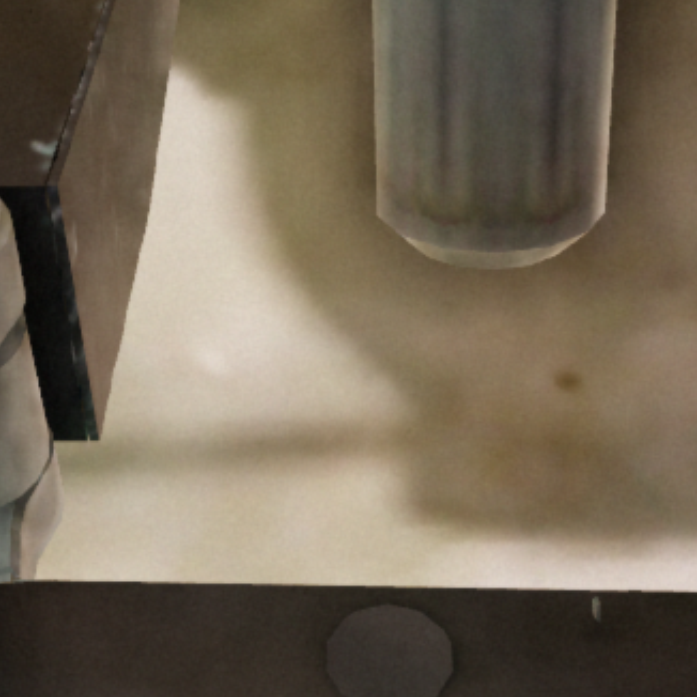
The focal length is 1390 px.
Query: What's the z-distance of the point at column 539, row 184 from the camera? Answer in inches. Leave out the unit.
Result: 6.0
Query: Distance of the point at column 270, row 623 from the lens? Answer in inches. Leave out the unit.
Result: 2.1
Query: Estimate how far from the lens the point at column 490, row 159 is. Answer in inches. Leave out the unit.
Result: 5.9
Query: In terms of depth, which comes first from the camera: the point at column 114, row 86 or the point at column 556, row 11?
Result: point at column 114, row 86
Query: The point at column 270, row 623 to the point at column 539, row 184, how far? Answer in inches. Leave out the unit.
Result: 4.2
